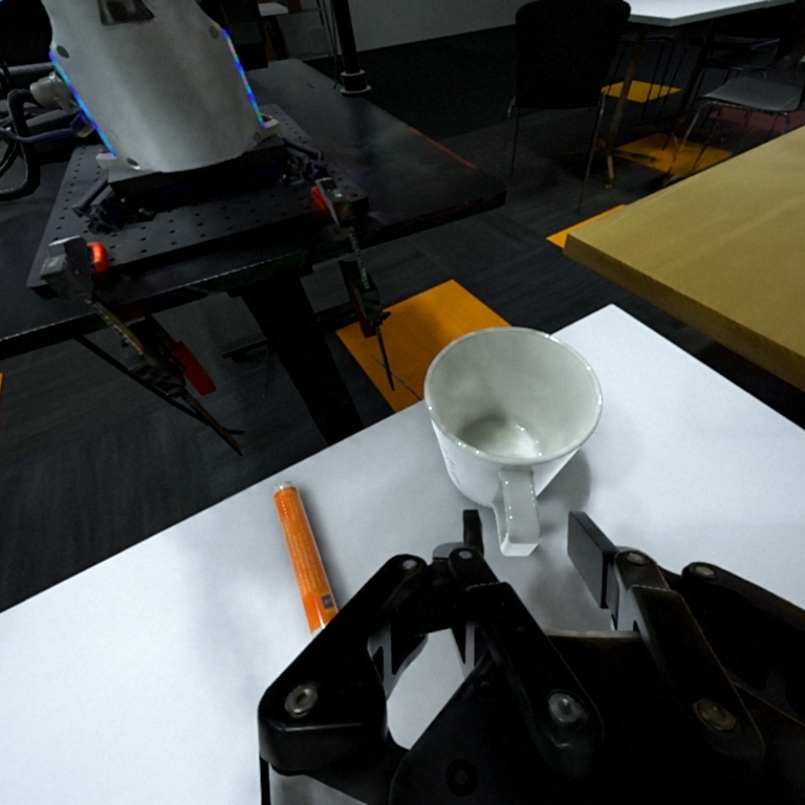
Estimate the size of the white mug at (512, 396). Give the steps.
Physical span ≈ 11.4 cm
Edge pixels: (465, 494), (544, 333)
Apparent span = √((544 − 465)² + (494 − 333)²) = 179 px
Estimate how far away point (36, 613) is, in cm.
21.0
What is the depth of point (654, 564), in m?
0.110
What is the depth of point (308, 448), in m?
1.107
